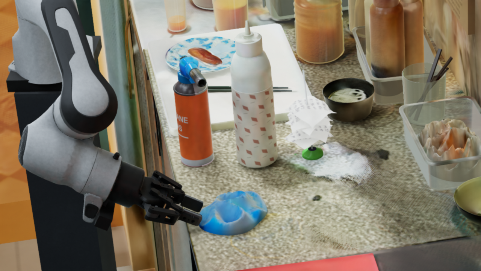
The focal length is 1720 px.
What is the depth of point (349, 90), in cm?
343.9
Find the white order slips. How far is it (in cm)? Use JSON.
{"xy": [313, 128], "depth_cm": 322.9}
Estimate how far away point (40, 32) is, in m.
3.589
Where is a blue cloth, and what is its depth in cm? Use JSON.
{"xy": [229, 217], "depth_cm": 309.7}
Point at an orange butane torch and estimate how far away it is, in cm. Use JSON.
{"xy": [192, 150], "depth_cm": 327.3}
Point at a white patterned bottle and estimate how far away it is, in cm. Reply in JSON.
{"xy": [251, 90], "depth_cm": 318.3}
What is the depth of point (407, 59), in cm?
349.0
